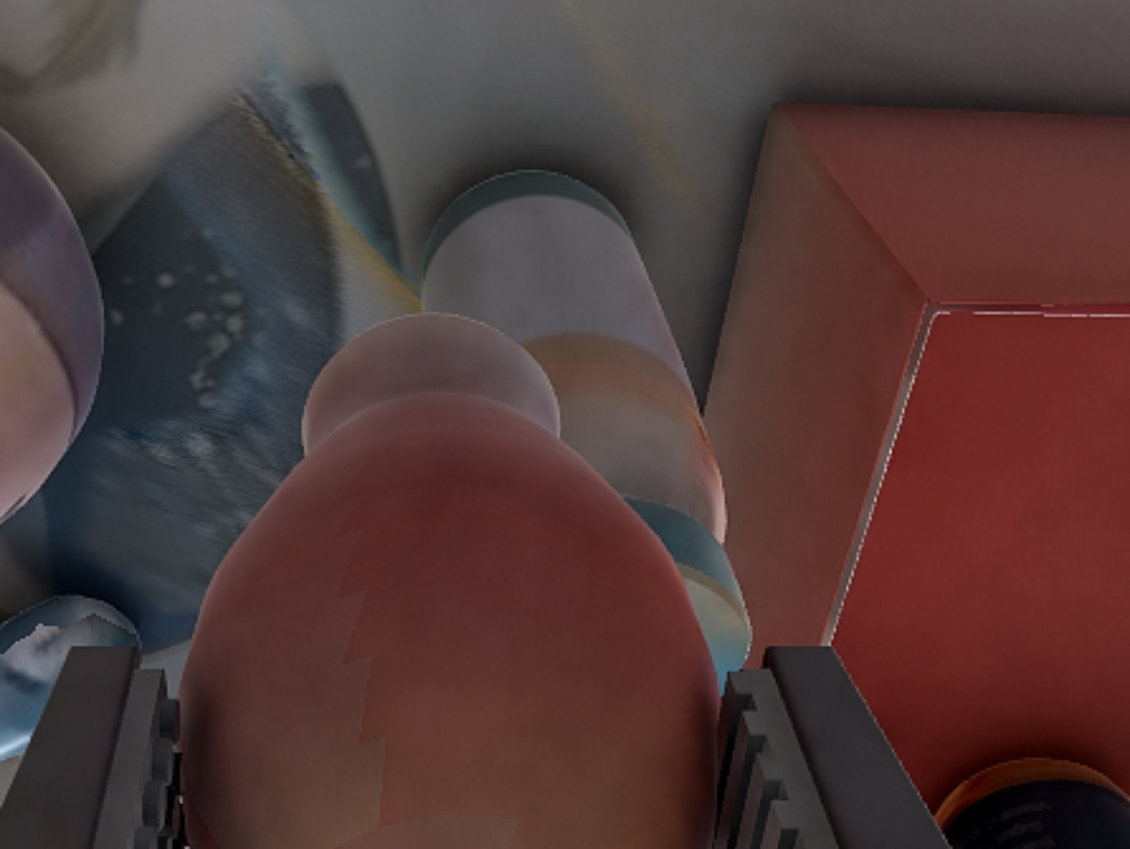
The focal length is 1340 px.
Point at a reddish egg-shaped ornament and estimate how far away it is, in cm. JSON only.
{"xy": [452, 817], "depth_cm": 8.1}
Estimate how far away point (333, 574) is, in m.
0.091
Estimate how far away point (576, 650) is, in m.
0.086
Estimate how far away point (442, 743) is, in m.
0.082
